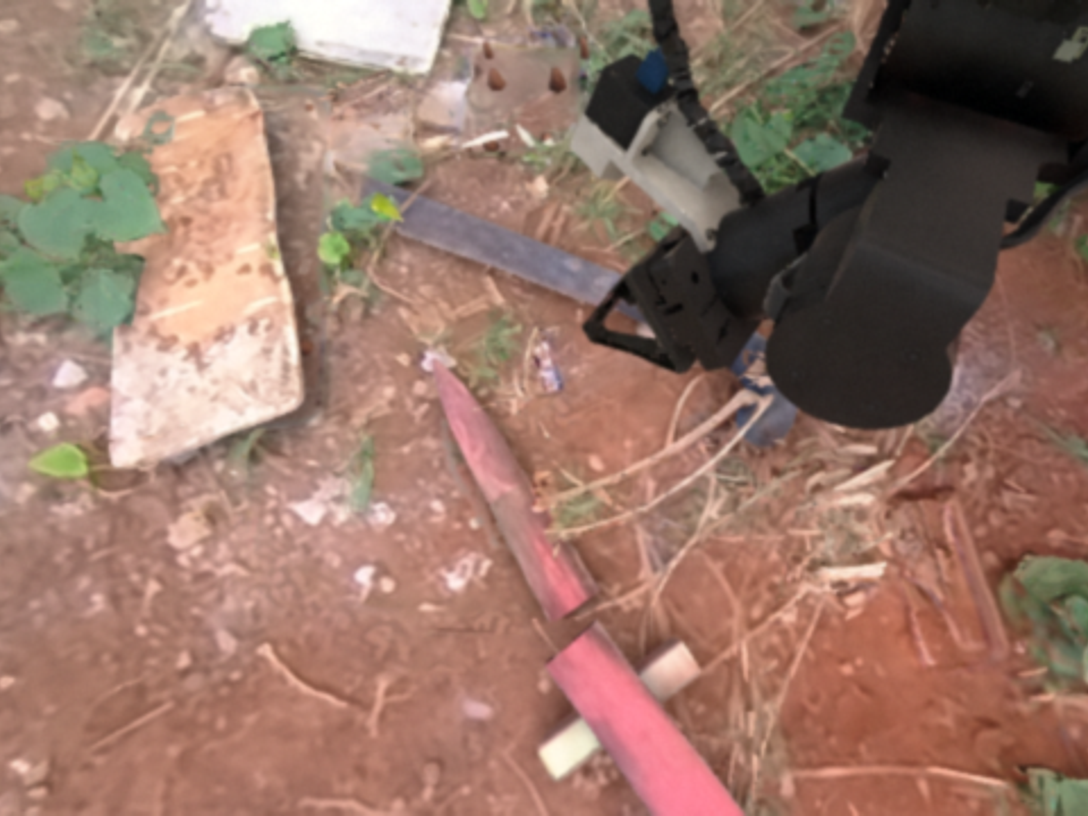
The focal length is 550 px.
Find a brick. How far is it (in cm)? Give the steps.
Position in the image: (563, 744)
Endpoints: (544, 763), (589, 729)
Span in the image = √((589 - 544)² + (763 - 729)²) = 56 px
Real span ≈ 3.2 cm
Depth = focal length × real span / span in the image = 550 × 3.2 / 56 = 31.4 cm
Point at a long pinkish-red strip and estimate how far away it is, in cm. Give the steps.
Position in the image: (649, 737)
Endpoints: (612, 761), (670, 717)
Span in the image = √((670 - 612)² + (761 - 717)²) = 73 px
Real span ≈ 4.1 cm
Depth = focal length × real span / span in the image = 550 × 4.1 / 73 = 30.9 cm
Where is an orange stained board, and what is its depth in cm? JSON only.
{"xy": [184, 329], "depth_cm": 43.2}
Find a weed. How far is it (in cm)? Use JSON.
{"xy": [1046, 576], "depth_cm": 35.7}
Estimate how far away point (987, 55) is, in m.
0.162
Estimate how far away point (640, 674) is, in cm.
33.8
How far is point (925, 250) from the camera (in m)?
0.150
